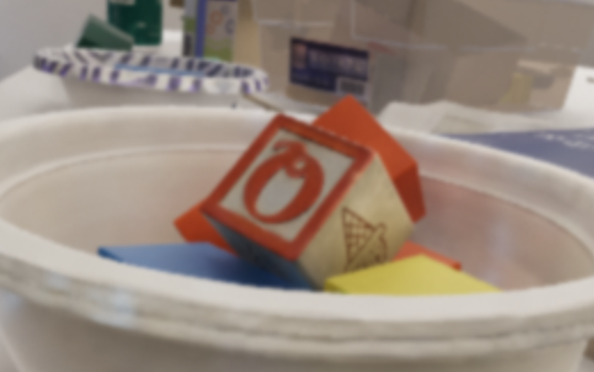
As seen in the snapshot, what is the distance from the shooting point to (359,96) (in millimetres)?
609

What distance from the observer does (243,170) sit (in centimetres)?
17.2

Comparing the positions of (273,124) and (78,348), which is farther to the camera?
(273,124)

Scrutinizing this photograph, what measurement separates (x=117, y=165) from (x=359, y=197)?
0.272 feet

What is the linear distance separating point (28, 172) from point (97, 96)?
12.00 inches

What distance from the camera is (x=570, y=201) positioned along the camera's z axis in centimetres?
19.1

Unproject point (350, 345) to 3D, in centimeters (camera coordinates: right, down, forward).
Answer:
(0.7, 2.1, 10.1)

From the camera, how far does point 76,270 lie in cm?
10.6

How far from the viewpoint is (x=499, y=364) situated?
4.84 inches

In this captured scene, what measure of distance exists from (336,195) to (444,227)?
77 mm

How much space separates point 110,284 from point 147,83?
0.366m

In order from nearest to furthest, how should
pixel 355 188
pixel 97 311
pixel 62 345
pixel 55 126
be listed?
pixel 97 311
pixel 62 345
pixel 355 188
pixel 55 126

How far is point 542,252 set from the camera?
0.196 meters

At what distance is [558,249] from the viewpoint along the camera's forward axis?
0.619 feet

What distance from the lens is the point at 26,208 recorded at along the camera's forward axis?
0.186m

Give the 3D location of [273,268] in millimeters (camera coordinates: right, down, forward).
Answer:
(-5, 18, 170)

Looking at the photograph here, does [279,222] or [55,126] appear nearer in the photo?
[279,222]
